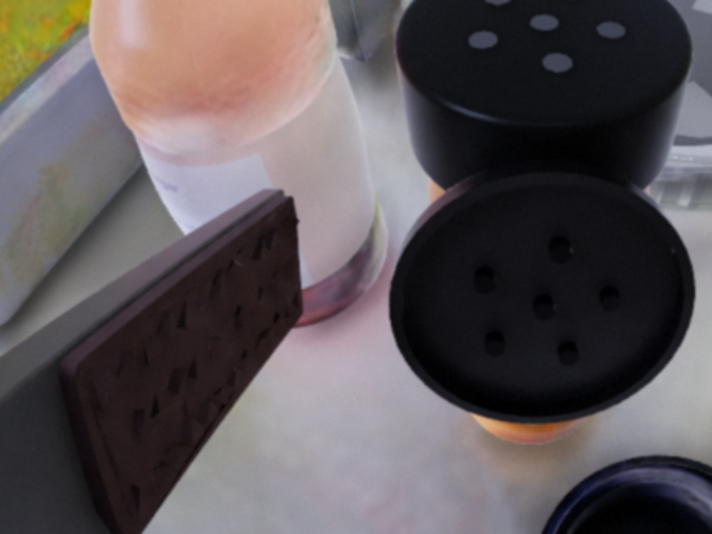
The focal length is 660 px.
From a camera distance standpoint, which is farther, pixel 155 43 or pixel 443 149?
pixel 155 43

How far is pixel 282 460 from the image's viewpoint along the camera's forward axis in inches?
6.90

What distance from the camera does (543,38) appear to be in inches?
3.15

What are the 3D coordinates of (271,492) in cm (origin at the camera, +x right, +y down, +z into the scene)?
(-2.4, 6.0, 17.1)

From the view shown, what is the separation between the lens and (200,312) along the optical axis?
72 mm

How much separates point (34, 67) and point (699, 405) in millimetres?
225

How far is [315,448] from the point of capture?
17.5 centimetres

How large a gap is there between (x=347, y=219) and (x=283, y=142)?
0.036 meters

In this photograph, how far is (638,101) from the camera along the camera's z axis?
7.0 centimetres

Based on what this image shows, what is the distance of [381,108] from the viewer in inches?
9.76

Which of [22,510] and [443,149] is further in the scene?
[443,149]

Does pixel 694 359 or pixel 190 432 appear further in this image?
pixel 694 359

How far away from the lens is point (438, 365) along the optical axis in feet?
0.297

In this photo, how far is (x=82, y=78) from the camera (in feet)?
0.683

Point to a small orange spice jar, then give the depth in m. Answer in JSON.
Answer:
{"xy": [518, 315], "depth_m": 0.084}

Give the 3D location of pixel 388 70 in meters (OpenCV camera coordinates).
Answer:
(0.012, -0.079, 0.261)

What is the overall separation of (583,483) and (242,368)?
3.38 inches

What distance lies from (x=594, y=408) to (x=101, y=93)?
197 mm
